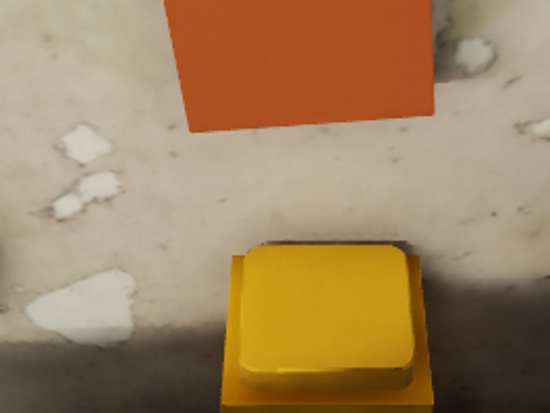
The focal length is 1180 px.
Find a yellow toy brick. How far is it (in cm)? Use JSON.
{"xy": [333, 395], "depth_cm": 17.5}
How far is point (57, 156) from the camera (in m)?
0.185
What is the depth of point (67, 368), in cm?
21.6
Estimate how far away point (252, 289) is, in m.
0.186
